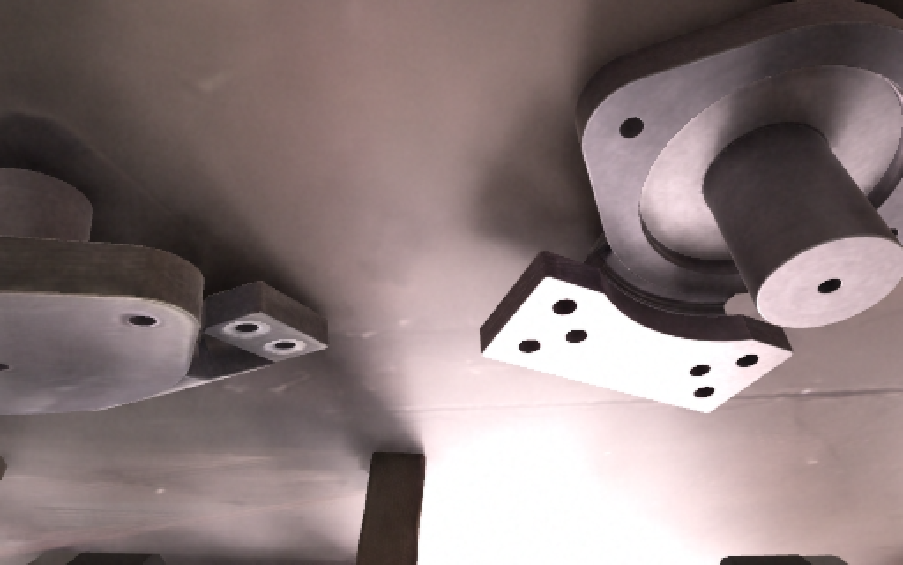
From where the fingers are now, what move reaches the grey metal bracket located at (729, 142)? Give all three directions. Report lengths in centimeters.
right by 11.4, then up by 9.7, then forward by 16.3
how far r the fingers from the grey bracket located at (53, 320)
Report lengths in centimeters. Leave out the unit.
18.2
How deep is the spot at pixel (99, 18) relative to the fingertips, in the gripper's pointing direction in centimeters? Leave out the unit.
13.5
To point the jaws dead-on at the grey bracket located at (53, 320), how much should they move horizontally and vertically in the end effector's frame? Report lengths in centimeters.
left by 13.4, then up by 2.8
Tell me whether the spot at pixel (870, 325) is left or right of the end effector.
right
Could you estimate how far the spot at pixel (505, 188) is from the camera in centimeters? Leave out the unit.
27.7
